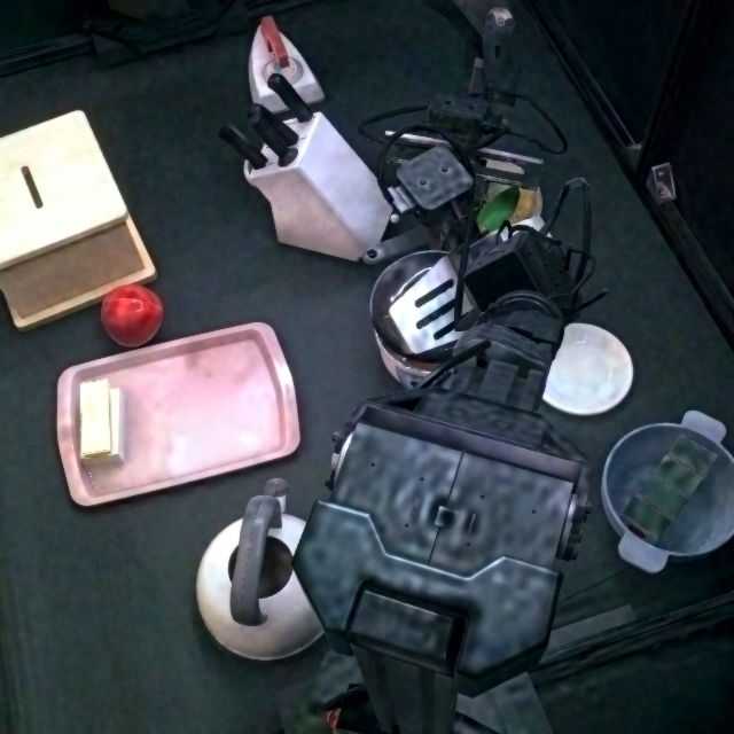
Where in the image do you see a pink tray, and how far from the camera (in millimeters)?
(220,382), 933 millimeters

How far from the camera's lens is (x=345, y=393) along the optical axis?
924mm

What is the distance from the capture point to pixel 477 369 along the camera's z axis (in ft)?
1.584

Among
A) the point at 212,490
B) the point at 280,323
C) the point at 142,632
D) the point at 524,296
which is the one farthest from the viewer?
the point at 280,323

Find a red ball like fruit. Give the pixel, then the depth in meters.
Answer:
(129, 321), 0.916 meters

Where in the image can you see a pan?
(419,234)

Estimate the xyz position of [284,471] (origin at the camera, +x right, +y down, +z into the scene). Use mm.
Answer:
(-76, 98, 888)

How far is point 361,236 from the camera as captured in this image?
3.139ft

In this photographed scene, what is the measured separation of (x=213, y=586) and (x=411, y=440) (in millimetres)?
451

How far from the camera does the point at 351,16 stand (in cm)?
117.2

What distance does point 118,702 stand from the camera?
2.610 feet

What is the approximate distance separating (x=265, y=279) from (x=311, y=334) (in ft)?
0.276

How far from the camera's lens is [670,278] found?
0.972 meters

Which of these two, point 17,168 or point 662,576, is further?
point 17,168

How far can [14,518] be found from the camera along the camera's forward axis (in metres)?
0.877

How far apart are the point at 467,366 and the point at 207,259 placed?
591 millimetres

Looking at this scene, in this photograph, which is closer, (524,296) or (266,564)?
(524,296)

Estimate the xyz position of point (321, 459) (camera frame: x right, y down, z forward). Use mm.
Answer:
(-42, 87, 893)

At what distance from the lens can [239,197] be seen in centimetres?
104.6

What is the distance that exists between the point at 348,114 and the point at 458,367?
67.7 cm
